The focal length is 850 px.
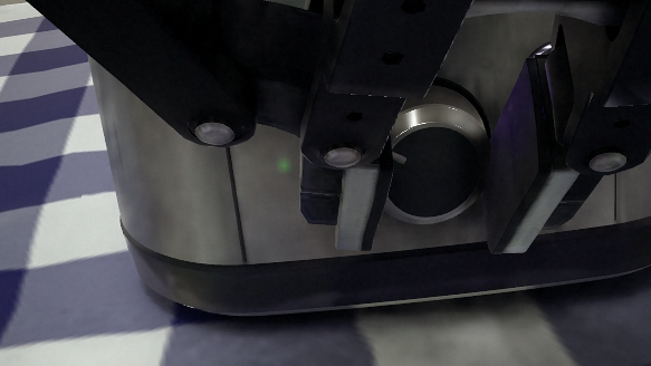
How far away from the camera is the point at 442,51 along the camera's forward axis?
3.71 inches

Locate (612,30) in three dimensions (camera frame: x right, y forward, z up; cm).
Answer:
(3.5, 10.3, 1.8)

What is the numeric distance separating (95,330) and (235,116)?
109 mm

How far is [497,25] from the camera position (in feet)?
0.55

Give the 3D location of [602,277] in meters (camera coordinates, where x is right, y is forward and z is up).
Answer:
(0.063, 0.192, -0.021)

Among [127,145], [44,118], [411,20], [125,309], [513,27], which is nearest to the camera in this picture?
[411,20]

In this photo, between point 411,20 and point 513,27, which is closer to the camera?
point 411,20

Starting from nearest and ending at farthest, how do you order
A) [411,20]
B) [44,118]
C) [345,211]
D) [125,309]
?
[411,20], [345,211], [125,309], [44,118]

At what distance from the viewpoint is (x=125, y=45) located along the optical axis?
0.10 metres

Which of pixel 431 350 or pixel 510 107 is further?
pixel 431 350

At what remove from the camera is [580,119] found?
4.60 inches

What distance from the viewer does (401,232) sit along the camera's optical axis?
0.599 ft

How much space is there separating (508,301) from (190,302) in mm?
75

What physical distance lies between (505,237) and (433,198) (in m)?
0.02

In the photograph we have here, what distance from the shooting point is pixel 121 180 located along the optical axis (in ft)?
0.65

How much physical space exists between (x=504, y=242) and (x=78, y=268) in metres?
0.13

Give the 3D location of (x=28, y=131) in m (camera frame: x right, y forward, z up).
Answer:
(-0.121, 0.341, 0.021)

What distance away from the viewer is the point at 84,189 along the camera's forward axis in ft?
0.93

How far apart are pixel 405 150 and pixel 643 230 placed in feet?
0.20

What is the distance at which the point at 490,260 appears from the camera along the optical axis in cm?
18.5

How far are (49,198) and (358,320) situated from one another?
13.2 centimetres

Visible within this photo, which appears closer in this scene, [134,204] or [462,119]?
[462,119]

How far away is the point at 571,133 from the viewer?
12.2 centimetres
